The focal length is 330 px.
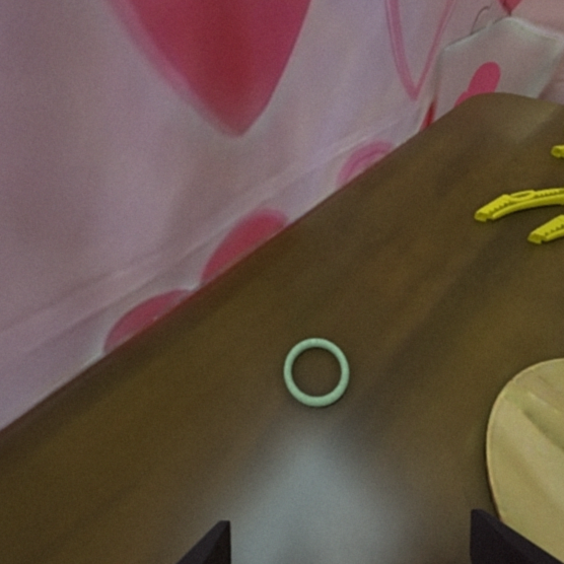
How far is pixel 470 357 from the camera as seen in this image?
20.0 cm

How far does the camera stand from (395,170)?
13.16 inches

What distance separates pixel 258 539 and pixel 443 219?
0.264 m

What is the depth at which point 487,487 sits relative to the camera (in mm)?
160

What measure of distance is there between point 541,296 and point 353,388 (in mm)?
154

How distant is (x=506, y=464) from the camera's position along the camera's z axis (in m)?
0.156

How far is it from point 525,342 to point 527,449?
7.1 centimetres

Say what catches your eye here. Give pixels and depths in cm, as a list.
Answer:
- pale green ring (343,363): 20.6 cm

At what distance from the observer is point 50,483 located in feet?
0.666

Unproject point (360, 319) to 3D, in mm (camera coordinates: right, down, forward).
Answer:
(58, 26, 231)

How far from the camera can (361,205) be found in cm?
30.7

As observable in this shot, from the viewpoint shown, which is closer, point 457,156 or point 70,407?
point 70,407

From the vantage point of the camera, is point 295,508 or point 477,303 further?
point 477,303

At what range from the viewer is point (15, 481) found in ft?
0.680

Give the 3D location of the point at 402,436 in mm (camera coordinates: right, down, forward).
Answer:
(69, 86, 181)

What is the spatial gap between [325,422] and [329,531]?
4.9cm

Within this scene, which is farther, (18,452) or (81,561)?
(18,452)

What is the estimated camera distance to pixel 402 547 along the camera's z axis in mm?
154
